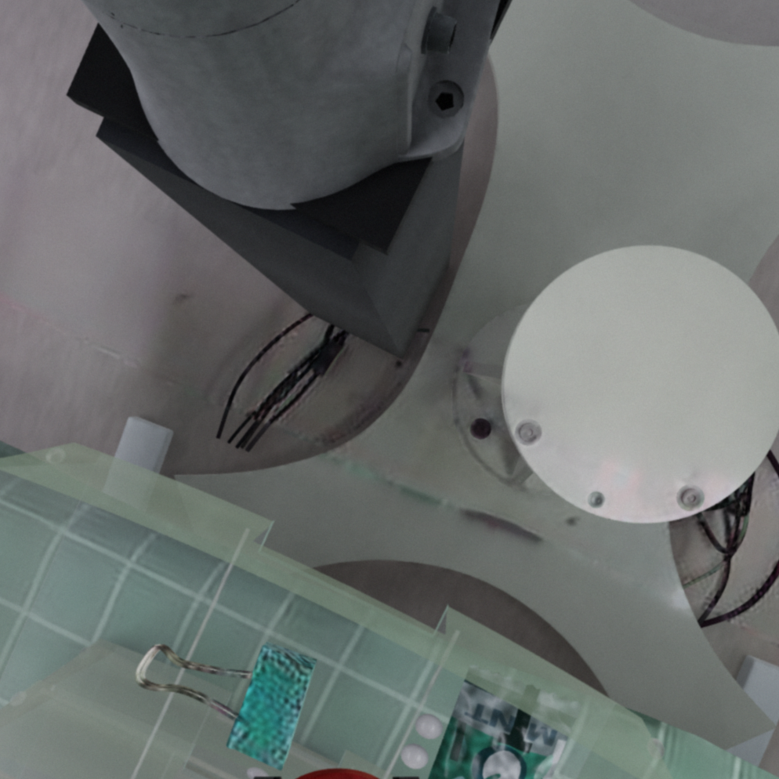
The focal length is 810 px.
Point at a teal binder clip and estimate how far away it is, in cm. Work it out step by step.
Location: (266, 739)
Opposite edges: (142, 658), (300, 715)
Size in the image = √((300 - 142)² + (715 - 658)²) = 168 px
Actual size ≈ 5.6 cm
Distance = focal length · actual size / size in the image = 810 · 5.6 / 168 = 27.0 cm
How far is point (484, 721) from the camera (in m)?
0.252
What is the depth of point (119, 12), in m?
0.237
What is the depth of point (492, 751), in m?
0.252
